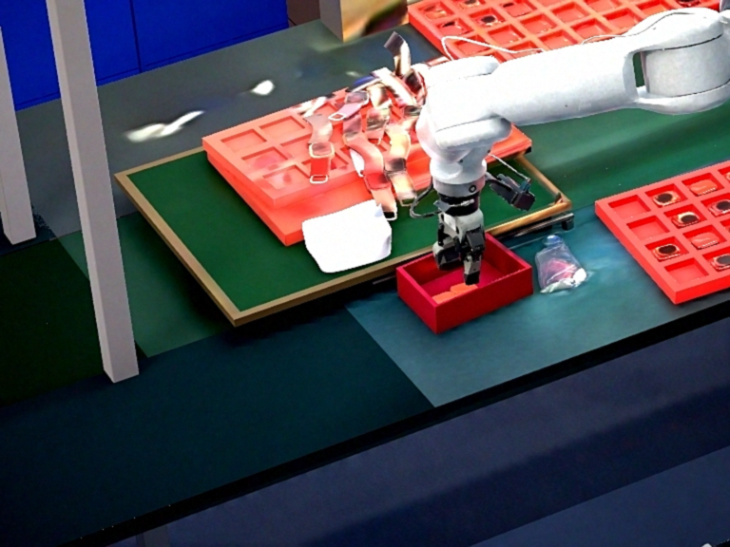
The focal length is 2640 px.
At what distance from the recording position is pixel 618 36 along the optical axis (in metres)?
3.401

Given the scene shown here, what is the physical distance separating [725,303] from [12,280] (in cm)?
108.9

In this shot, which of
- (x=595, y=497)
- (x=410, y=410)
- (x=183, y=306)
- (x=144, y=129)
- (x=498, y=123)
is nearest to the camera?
(x=498, y=123)

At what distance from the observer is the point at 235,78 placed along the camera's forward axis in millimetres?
4525

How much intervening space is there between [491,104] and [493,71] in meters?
0.051

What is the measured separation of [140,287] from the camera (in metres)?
4.030

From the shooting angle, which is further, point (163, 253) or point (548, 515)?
point (548, 515)

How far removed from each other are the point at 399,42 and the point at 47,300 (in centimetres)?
74.9

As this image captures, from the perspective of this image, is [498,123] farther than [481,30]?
No

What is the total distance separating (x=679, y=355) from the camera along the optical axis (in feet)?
16.496

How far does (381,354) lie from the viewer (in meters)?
3.833

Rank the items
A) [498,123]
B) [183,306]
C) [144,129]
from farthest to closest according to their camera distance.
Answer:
[144,129]
[183,306]
[498,123]

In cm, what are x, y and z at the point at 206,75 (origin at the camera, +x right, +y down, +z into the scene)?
(-27.2, -34.1, 454.0)

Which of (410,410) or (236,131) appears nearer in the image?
(410,410)

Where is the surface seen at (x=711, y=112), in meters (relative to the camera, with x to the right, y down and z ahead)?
(0.568, -0.264, 4.330)

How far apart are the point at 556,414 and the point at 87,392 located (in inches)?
52.60

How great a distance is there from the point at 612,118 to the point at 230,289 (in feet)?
2.595

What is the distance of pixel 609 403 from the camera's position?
4.922 m

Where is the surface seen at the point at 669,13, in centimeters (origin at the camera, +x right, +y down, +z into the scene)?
(39.4, -33.6, 341.5)

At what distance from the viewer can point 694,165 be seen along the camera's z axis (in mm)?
4202

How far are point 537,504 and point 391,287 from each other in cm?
86.5

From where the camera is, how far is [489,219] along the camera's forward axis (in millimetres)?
4014

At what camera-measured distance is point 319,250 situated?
3.914m
